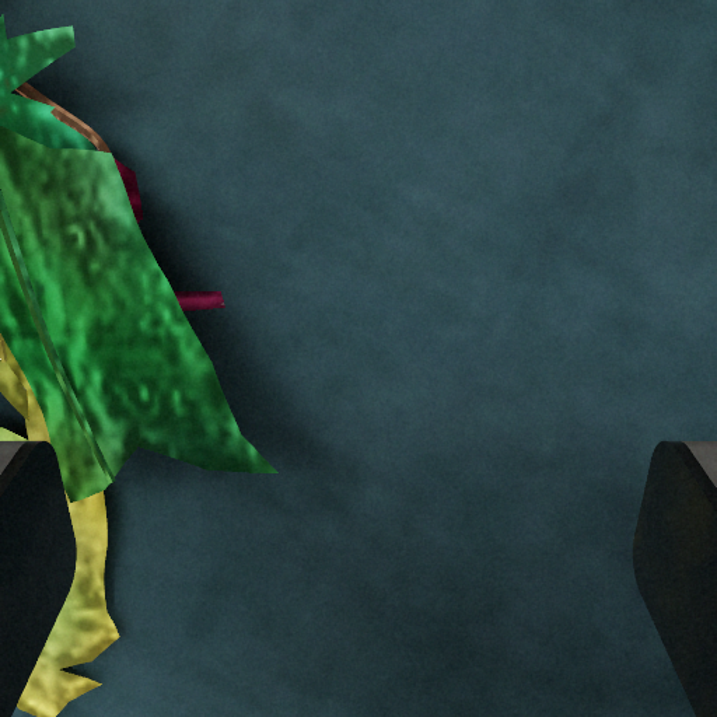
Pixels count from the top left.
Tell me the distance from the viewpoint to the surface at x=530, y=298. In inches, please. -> 6.6
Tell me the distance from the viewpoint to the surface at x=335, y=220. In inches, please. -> 6.7
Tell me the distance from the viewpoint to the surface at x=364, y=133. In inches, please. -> 6.6
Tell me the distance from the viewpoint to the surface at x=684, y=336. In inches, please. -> 6.5
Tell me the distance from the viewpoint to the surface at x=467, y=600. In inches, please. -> 6.9
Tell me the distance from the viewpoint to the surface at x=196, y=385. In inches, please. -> 5.4
